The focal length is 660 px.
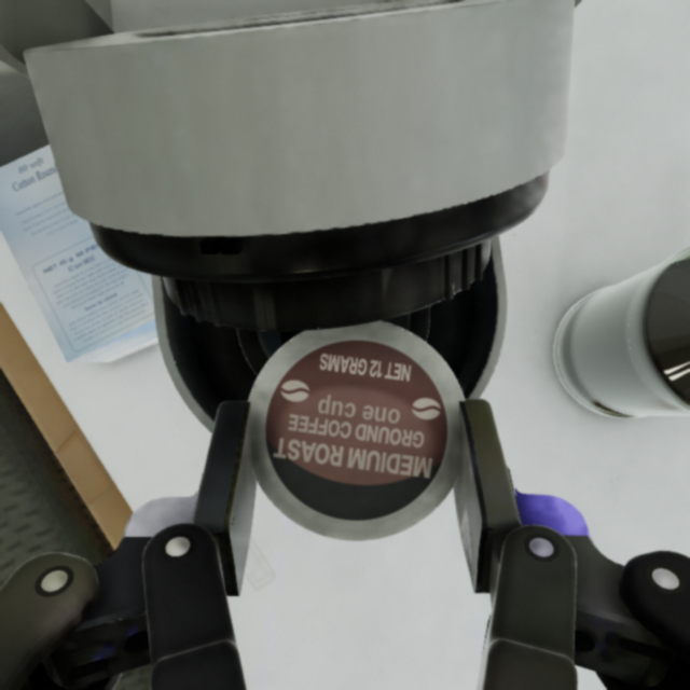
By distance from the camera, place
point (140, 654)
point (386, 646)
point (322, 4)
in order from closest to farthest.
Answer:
1. point (140, 654)
2. point (322, 4)
3. point (386, 646)

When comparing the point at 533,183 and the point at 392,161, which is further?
the point at 533,183

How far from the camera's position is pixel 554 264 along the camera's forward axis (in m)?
0.49

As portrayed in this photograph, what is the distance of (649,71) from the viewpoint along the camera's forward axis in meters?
0.50

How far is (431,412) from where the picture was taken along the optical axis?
14.6cm

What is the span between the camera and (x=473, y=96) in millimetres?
92

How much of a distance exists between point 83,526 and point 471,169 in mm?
542

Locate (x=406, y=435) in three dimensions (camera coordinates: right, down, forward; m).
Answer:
(0.014, 0.020, 0.146)

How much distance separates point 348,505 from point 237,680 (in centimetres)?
6.2

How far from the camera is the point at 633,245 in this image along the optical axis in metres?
0.49

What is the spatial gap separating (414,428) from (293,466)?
2.8 cm

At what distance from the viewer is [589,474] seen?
18.53 inches

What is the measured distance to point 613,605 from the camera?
10.7cm

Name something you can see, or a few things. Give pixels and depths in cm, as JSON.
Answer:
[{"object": "coffee pod", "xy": [364, 409], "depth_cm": 14.5}]

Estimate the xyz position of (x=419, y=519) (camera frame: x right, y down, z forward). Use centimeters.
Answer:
(1.7, 3.9, 14.7)

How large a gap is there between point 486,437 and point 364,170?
0.220 ft

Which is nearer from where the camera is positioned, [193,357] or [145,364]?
[193,357]

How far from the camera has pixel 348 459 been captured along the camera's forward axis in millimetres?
146
